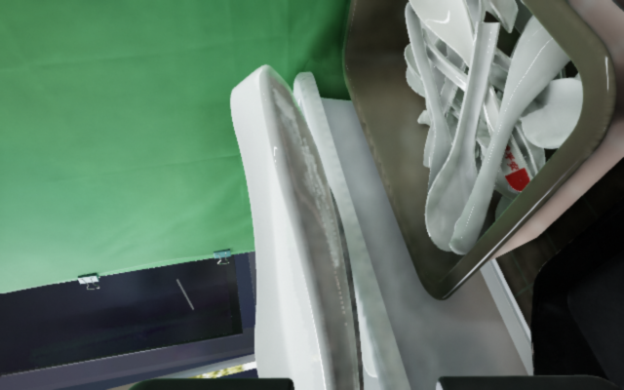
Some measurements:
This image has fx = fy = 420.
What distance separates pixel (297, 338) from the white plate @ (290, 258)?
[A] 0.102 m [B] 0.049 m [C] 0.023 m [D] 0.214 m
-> B
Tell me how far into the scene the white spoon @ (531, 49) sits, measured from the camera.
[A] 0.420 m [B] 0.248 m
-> B
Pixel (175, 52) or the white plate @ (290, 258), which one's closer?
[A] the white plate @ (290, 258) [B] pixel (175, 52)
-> A
